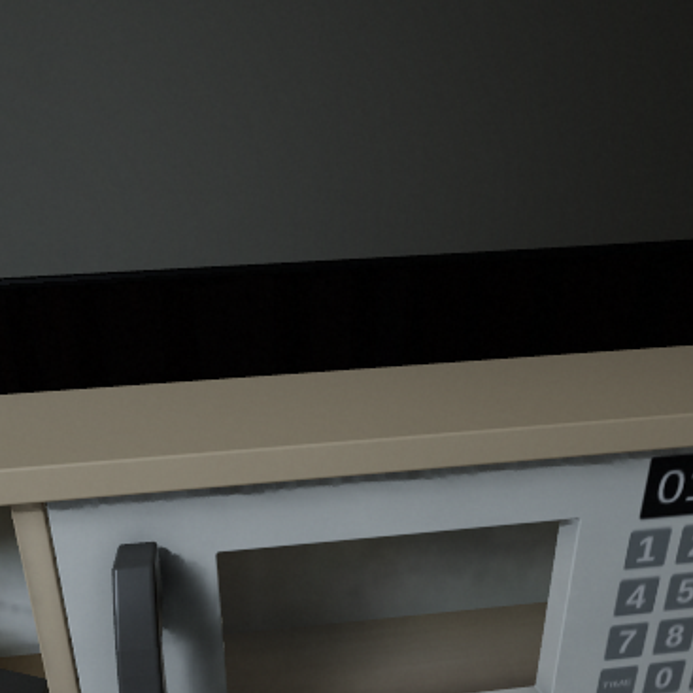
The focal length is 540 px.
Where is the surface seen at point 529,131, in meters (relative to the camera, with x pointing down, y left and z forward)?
(-0.510, -0.442, 1.730)

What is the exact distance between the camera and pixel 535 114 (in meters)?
1.73

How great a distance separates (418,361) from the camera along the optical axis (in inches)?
44.66

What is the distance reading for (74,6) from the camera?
4.294 feet

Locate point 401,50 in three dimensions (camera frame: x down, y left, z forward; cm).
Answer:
(-67.2, -9.6, 158.5)

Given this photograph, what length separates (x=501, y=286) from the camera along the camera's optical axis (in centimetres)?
116.1

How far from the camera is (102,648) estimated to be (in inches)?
5.76

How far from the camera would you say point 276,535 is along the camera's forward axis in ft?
0.52

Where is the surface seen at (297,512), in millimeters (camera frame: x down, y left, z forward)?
(54, 16, 161)

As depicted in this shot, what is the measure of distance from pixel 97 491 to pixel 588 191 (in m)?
1.86

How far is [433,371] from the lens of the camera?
0.28 m

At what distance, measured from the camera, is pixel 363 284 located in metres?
1.07

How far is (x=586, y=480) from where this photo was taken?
7.39 inches
